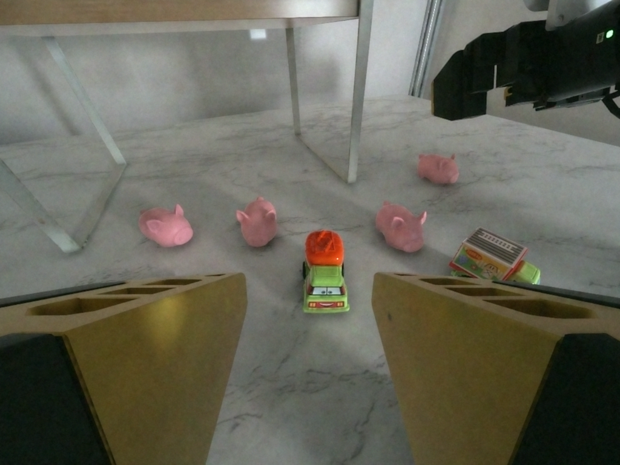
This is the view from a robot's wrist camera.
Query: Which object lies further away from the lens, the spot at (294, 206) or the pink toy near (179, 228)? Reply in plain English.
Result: In terms of distance to the camera, between the spot at (294, 206) and the pink toy near (179, 228) the larger belongs to the spot at (294, 206).
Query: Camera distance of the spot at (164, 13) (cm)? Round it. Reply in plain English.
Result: The spot at (164, 13) appears at a camera distance of 15 centimeters.
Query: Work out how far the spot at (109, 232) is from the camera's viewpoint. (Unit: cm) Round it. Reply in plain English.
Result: The distance between the lens and the spot at (109, 232) is 23 centimeters.
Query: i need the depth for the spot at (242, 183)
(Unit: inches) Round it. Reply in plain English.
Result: From the lens, the spot at (242, 183) is about 12 inches away.
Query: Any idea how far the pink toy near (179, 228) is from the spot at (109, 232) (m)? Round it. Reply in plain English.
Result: The 3D distance between the pink toy near (179, 228) and the spot at (109, 232) comes to 0.09 meters.
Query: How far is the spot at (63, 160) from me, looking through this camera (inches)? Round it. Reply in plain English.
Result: The spot at (63, 160) appears at a camera distance of 15 inches.
